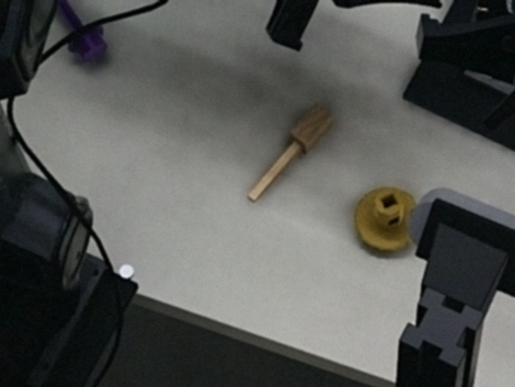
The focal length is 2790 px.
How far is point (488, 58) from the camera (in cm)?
164.6
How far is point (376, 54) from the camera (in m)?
1.873
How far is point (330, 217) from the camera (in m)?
1.839
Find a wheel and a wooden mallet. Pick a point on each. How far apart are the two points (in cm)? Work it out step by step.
Wheel: at (376, 209), depth ≈ 180.0 cm
Wooden mallet: at (316, 124), depth ≈ 183.8 cm
Offset in the image plane ≈ 7.1 cm
Depth offset = 183.8 − 180.0 = 3.8 cm
Straight-line distance = √(offset in the image plane² + depth offset²) = √(7.1² + 3.8²) = 8.1 cm
